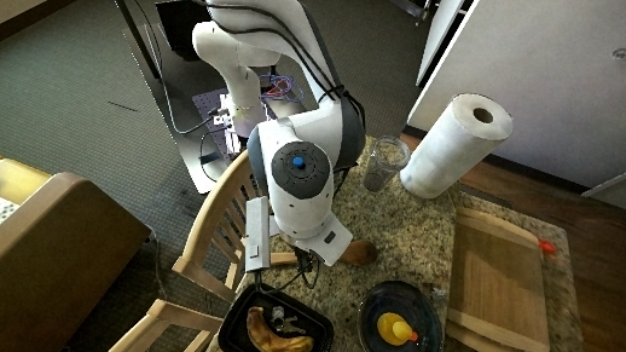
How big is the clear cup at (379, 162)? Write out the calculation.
Real size ≈ 16.0 cm
Edges: (362, 180), (403, 141)
Apparent size = √((403 - 362)² + (180 - 141)²) = 57 px
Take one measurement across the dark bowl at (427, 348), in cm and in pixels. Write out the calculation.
Real size ≈ 18.1 cm
Edges: (358, 330), (442, 330)
Apparent size = 442 - 358 = 84 px
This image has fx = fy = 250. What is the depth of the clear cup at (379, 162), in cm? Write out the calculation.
Depth = focal length × real size / apparent size = 250 × 16.0 / 57 = 70.2 cm
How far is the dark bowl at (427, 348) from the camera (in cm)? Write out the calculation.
Depth = focal length × real size / apparent size = 250 × 18.1 / 84 = 53.9 cm
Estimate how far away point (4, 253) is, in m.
0.83
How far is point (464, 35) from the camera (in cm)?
151.7
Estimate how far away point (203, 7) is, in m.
1.19
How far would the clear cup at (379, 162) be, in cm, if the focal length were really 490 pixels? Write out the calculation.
Depth = focal length × real size / apparent size = 490 × 16.0 / 57 = 137.5 cm
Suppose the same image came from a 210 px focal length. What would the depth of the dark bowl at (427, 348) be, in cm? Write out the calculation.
Depth = focal length × real size / apparent size = 210 × 18.1 / 84 = 45.3 cm
